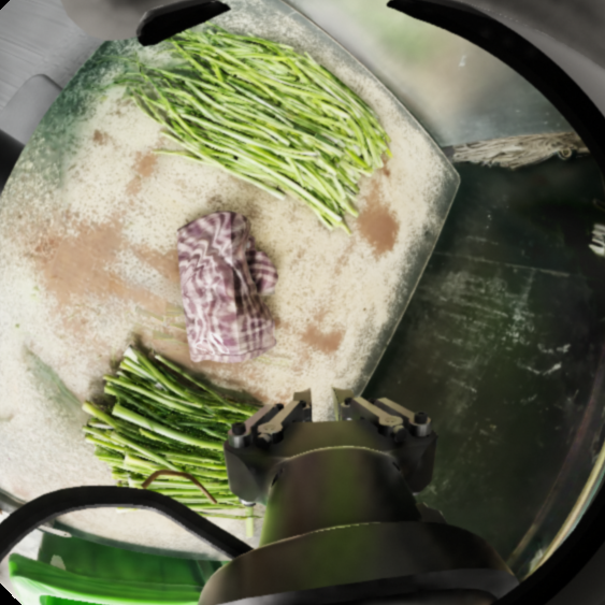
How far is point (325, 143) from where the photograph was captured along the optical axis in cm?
33.6

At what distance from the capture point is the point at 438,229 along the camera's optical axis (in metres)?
0.513

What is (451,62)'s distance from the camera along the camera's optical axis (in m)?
0.286

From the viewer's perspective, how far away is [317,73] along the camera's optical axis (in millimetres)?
310

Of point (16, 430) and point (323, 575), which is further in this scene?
point (16, 430)

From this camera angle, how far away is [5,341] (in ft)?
0.783

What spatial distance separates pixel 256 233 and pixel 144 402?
263 mm

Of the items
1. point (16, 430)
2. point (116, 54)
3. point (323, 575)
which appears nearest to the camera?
point (323, 575)

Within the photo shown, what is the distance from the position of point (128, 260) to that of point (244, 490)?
0.299m

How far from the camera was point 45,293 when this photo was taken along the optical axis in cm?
26.0

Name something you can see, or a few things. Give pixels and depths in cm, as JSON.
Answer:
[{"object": "purple plaid cloth", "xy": [240, 318], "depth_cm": 33.7}]

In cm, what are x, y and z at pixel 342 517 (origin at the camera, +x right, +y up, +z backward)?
(0.8, -4.7, -5.1)

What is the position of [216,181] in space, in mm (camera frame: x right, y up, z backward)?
(-106, 148, -327)

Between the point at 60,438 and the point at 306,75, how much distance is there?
61.4cm

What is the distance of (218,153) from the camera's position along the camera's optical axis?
0.311m

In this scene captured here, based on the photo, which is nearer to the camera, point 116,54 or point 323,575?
point 323,575

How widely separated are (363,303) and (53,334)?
0.457 m

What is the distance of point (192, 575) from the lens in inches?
16.86
